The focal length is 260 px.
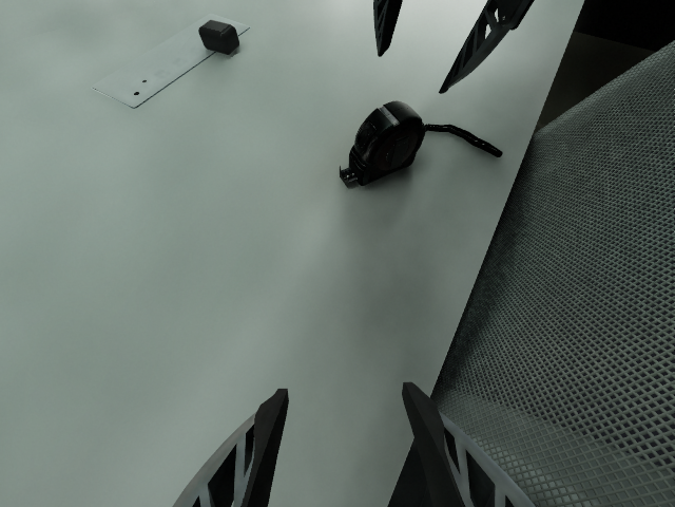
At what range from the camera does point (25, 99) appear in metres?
0.436

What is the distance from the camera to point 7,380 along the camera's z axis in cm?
25.0

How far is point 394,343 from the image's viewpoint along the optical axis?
26.3 cm

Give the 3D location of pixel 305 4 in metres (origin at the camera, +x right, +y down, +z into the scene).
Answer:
(-0.072, -0.553, 0.578)

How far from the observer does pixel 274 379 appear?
0.817 feet

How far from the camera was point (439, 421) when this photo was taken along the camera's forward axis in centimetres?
9.0

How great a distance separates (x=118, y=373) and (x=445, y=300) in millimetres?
338

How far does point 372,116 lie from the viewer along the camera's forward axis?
0.971 feet

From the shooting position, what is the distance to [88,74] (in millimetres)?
467

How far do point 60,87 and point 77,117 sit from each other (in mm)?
102

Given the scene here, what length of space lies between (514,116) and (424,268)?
31.7 centimetres

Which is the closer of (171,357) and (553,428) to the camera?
(553,428)

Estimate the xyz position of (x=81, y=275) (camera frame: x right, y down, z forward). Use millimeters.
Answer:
(-292, 25, 297)

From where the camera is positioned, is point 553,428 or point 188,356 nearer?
point 553,428

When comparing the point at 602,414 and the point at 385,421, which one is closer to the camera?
the point at 602,414

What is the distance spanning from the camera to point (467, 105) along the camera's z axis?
426 mm

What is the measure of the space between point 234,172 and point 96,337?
24.4cm
